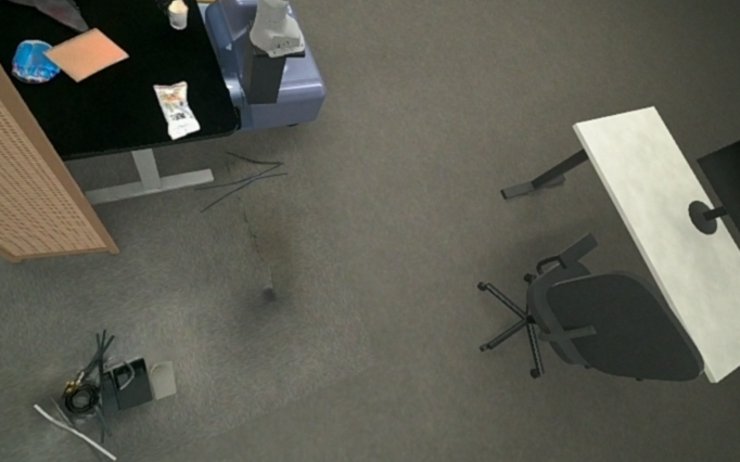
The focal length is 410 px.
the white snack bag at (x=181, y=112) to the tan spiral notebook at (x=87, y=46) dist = 0.4 m
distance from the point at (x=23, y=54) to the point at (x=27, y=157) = 0.5 m
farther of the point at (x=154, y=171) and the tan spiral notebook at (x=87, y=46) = The point at (x=154, y=171)
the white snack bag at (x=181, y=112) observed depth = 1.4 m
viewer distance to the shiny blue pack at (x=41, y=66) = 1.3 m
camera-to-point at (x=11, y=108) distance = 0.9 m
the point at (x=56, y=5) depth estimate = 1.4 m
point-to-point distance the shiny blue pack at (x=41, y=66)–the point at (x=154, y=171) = 0.6 m
